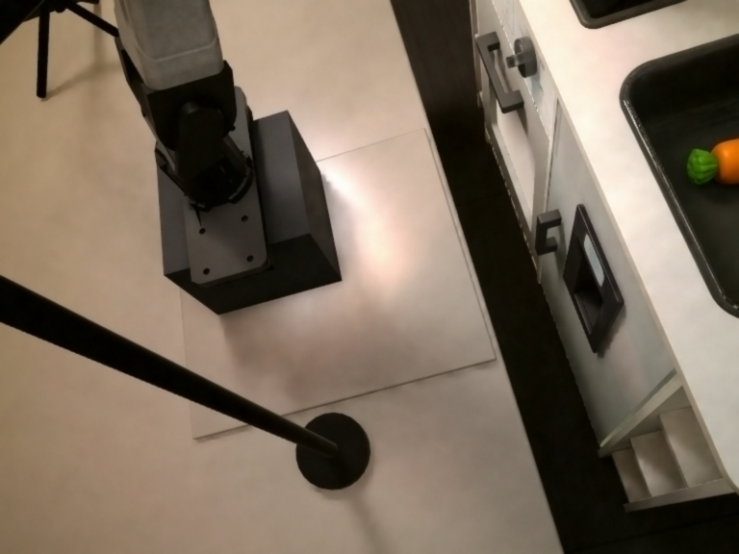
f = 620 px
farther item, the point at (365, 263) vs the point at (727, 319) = point at (365, 263)
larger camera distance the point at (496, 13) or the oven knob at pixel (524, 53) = point at (496, 13)
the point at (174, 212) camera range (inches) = 23.0
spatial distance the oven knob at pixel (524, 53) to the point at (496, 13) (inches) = 6.7
